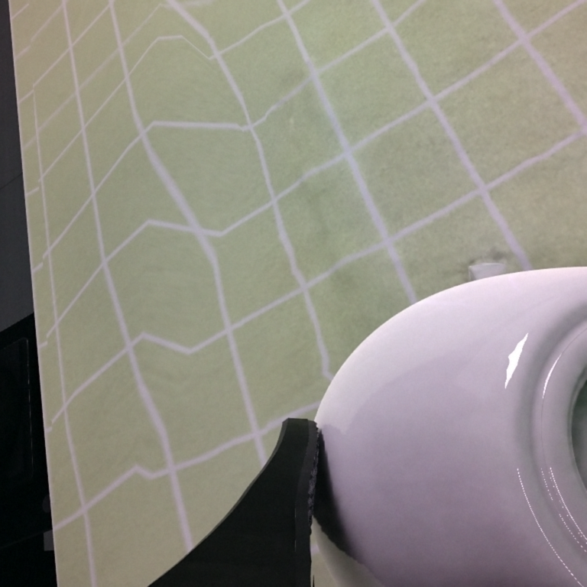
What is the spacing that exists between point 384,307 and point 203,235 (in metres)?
0.10

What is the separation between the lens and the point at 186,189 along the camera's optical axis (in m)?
0.30

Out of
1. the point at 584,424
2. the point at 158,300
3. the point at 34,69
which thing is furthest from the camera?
the point at 34,69

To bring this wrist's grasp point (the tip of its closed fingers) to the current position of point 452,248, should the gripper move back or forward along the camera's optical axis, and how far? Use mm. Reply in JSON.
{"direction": "forward", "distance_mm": 95}

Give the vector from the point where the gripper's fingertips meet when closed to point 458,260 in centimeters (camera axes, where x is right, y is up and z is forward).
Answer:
(1.7, 4.7, 9.2)

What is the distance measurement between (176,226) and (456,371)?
0.23 meters

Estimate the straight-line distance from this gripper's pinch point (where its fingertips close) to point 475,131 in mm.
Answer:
144

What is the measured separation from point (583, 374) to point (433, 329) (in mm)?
24

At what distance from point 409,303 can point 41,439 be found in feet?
0.69

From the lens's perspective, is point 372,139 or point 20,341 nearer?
point 372,139

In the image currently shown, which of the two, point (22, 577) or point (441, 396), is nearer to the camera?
point (441, 396)

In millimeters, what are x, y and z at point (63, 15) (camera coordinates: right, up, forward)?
(-160, 192, 411)

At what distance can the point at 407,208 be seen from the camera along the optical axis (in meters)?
0.23

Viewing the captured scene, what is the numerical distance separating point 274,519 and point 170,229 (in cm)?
22.9

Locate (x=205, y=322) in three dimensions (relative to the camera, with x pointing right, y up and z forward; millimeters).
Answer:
(-39, -13, 263)

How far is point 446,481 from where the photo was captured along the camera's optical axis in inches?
2.79

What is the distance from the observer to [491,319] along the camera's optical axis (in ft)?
0.25

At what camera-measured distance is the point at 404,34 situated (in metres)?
0.26

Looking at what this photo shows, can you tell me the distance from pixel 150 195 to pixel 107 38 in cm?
13.5

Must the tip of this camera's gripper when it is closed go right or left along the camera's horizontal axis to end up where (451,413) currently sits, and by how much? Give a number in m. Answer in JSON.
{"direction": "left", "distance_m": 0.022}

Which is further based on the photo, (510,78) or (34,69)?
(34,69)

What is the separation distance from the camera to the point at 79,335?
303 mm

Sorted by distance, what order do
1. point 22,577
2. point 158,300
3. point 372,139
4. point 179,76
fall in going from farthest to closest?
point 22,577, point 179,76, point 158,300, point 372,139

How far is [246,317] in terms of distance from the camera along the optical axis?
25.3 centimetres

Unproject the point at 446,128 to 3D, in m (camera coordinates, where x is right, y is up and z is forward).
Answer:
(0.060, 0.064, 0.231)

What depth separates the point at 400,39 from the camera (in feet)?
0.84

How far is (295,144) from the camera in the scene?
0.879ft
